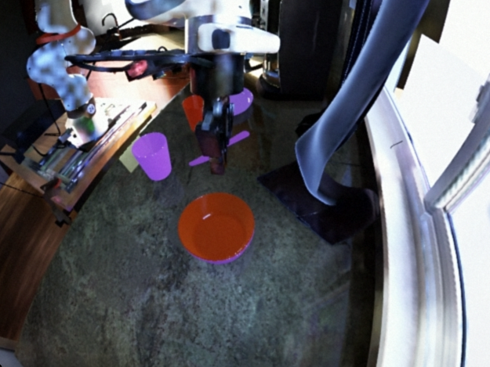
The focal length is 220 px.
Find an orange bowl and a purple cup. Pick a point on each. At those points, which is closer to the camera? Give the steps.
Orange bowl: pixel (230, 228), depth ≈ 37.2 cm
Purple cup: pixel (146, 147), depth ≈ 44.6 cm
Compare the depths: 37.2 < 44.6
Closer: orange bowl
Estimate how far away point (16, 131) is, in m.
0.66
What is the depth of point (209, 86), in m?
0.26
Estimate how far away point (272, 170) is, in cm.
47.5
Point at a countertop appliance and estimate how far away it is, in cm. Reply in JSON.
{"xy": [318, 26], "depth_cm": 50.6}
